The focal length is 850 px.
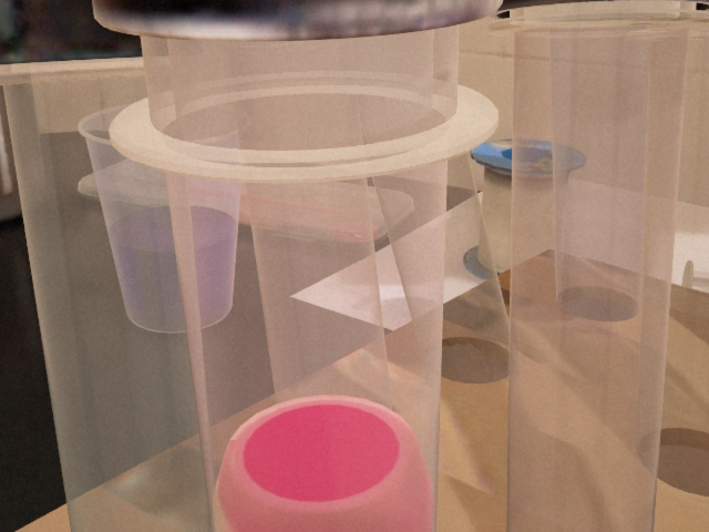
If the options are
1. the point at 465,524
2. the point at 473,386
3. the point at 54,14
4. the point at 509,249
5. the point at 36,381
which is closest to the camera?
the point at 54,14

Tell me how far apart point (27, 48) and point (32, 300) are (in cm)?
31.1

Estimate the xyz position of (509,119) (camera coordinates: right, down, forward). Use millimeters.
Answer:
(135, -128, 749)

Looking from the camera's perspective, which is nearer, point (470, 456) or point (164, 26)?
point (164, 26)

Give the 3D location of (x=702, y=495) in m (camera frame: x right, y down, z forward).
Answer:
(0.064, 0.042, 0.157)

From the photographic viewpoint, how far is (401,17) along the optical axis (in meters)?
0.053

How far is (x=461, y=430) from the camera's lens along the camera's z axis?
17.7 centimetres

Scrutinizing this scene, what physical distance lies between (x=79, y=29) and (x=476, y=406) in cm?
11.9

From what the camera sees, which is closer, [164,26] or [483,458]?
[164,26]

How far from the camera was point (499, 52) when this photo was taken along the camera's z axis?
0.732 meters

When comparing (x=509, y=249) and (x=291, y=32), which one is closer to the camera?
(x=291, y=32)

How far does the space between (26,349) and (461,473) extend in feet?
0.794

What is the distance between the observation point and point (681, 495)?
0.157 meters

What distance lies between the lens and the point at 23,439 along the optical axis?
292 millimetres

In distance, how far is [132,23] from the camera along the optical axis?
0.181 feet

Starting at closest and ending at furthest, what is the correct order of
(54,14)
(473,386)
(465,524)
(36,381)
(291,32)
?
(291,32) < (54,14) < (465,524) < (473,386) < (36,381)

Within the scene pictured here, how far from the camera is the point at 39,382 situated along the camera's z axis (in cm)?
32.6

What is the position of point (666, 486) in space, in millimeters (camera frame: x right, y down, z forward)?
(58, 41, 160)

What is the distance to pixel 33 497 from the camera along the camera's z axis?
265mm

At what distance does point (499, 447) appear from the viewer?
0.171 metres

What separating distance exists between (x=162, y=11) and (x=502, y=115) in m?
0.721
